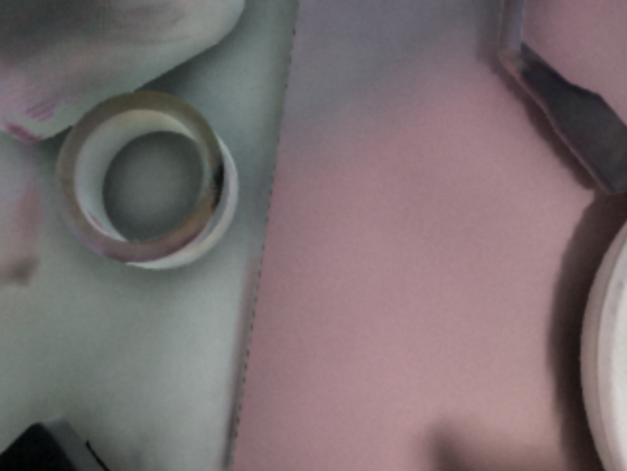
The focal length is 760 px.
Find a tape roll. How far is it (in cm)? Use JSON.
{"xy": [155, 168], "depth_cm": 16.9}
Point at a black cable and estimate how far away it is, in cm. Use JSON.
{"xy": [622, 149], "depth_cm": 13.5}
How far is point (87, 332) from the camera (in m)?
0.165
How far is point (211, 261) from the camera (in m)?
0.164
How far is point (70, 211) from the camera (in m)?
0.151
